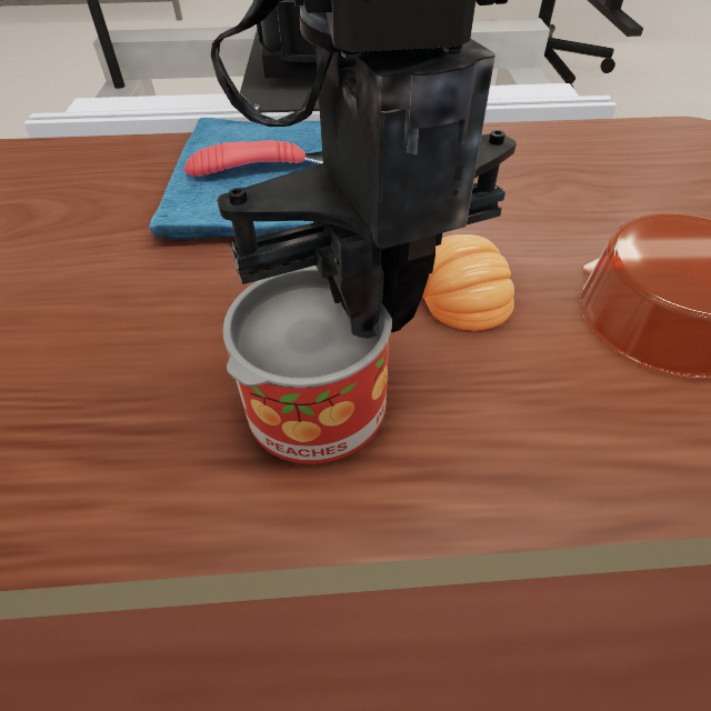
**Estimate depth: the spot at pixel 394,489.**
8.5 inches

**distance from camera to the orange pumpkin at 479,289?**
10.4 inches

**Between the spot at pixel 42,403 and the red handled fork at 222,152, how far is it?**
7.6 inches

